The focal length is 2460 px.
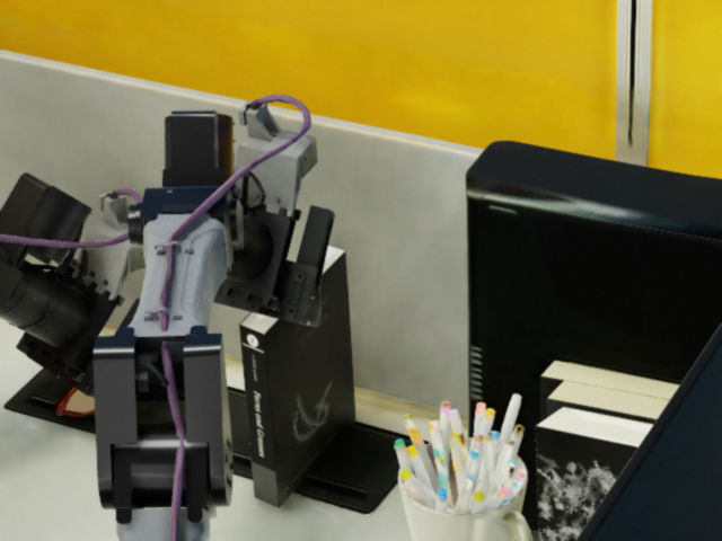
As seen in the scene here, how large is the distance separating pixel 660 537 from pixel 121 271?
0.778m

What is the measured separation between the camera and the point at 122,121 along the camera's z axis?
229.8 cm

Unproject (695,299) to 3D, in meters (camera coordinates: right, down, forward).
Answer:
(0.267, 0.023, 1.961)

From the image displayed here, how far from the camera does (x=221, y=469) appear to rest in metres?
1.730

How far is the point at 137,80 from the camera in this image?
2.274m

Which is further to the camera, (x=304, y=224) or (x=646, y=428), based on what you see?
(x=304, y=224)

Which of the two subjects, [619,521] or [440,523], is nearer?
[619,521]

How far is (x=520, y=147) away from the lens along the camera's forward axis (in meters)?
2.059

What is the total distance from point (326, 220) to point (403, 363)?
251mm

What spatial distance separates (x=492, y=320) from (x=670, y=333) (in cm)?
15.8

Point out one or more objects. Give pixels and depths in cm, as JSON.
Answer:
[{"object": "black rectangular tray", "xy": [324, 491], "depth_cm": 222.3}]

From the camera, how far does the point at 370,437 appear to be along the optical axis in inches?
90.13

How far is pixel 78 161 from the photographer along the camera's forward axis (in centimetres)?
235.1

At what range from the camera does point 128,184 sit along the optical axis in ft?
7.665

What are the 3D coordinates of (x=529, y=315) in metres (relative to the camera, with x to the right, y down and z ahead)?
(0.140, 0.037, 2.040)

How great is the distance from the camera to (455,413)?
208.3 cm

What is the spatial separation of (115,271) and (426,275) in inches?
11.34
